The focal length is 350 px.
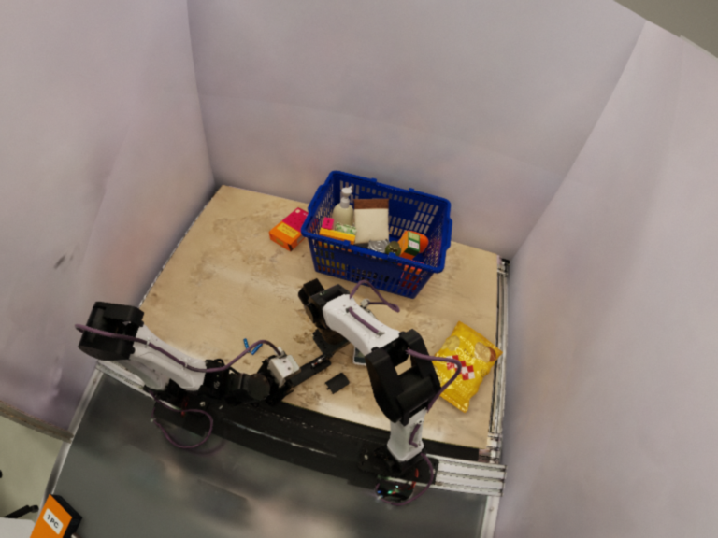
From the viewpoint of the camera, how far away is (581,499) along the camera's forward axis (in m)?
0.451

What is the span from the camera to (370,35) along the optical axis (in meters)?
0.740

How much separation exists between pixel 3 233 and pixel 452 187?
1201 mm

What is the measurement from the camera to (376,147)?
101.3 cm

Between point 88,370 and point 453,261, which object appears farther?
point 453,261

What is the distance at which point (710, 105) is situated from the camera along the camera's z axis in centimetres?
31.7

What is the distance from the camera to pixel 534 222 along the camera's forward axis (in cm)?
106.9

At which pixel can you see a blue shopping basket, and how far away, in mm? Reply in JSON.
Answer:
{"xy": [372, 264], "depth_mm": 966}

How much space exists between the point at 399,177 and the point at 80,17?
39.50 inches

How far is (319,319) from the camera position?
691mm

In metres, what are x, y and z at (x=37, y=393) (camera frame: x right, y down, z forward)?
(-0.808, 0.314, 0.568)

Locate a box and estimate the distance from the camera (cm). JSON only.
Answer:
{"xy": [53, 517], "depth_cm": 47.6}

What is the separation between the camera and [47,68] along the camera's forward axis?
41.0cm

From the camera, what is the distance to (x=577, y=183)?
2.687 feet

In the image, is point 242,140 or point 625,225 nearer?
point 625,225

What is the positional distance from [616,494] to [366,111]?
1.065m

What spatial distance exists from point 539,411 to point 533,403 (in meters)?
0.045

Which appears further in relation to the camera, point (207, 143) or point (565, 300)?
point (207, 143)

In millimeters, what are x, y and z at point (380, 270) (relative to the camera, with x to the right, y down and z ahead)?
(62, 4, 978)
